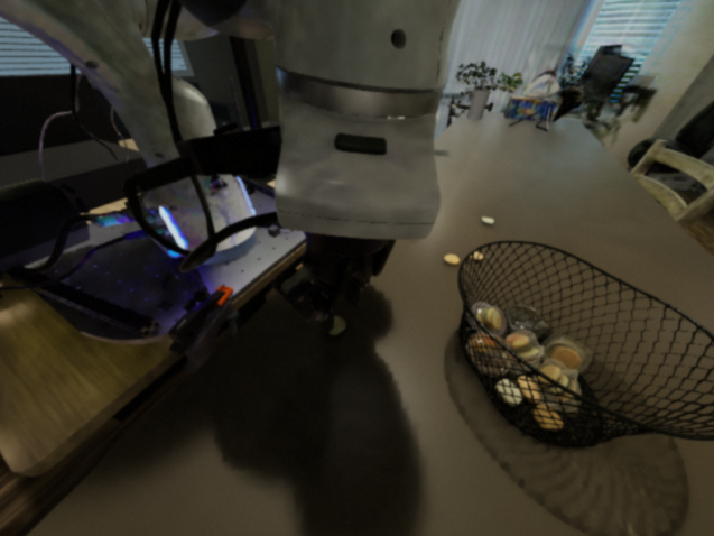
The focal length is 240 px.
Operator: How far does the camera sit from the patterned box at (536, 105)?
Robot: 52 inches
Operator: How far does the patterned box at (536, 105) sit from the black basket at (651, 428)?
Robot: 69 inches
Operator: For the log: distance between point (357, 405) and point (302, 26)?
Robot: 11 inches
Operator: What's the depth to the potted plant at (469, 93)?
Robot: 52 inches
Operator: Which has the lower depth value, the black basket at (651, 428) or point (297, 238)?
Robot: the black basket at (651, 428)
